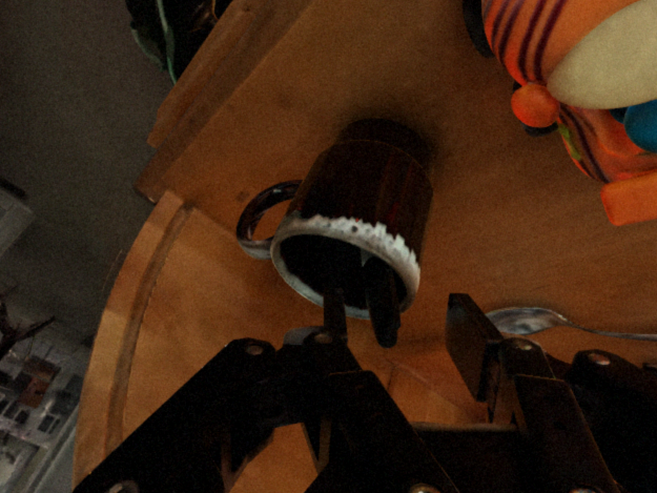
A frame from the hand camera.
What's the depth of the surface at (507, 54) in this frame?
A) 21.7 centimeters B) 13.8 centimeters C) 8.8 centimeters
B
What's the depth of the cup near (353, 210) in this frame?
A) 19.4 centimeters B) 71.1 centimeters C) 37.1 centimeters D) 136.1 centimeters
A
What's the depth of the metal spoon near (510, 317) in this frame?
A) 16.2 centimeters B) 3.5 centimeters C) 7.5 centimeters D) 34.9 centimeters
D
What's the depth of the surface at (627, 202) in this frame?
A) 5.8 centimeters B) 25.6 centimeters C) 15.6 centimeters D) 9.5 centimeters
C
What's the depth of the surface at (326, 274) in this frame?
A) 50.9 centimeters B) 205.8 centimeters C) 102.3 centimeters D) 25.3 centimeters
D
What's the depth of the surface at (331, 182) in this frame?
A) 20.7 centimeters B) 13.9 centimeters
A
